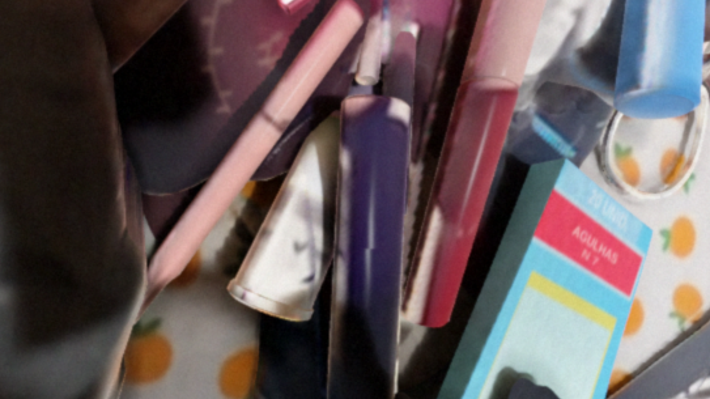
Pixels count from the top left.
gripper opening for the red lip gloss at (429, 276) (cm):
1.6
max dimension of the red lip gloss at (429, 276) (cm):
7.2
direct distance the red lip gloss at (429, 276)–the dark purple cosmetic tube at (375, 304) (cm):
2.3
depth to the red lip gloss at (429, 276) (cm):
10.6
